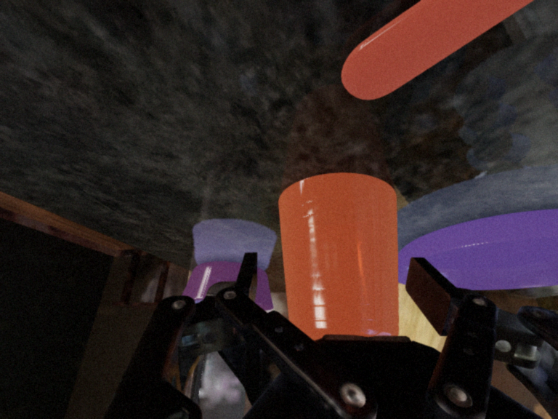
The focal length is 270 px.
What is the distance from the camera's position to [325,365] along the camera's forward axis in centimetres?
7.2

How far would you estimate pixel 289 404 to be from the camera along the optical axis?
69 mm

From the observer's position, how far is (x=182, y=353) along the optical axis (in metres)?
0.103

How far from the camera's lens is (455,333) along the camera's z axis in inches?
3.36

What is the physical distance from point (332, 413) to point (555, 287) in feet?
1.259

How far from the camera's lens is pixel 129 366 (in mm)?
75

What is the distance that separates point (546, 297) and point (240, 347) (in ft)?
1.352

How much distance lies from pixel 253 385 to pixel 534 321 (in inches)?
4.09

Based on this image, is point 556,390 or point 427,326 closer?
point 556,390

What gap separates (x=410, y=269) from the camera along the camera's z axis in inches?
5.93

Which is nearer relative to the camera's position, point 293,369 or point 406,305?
point 293,369

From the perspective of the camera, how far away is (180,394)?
2.68 inches

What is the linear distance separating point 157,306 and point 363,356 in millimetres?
73

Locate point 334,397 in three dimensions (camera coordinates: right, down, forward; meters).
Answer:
(0.013, 0.044, 0.064)

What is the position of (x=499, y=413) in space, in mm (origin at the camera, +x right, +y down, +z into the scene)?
(55, 51, 68)

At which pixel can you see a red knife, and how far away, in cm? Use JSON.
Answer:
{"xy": [373, 75], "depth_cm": 8.6}

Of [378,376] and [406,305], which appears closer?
[378,376]

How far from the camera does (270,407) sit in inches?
2.67
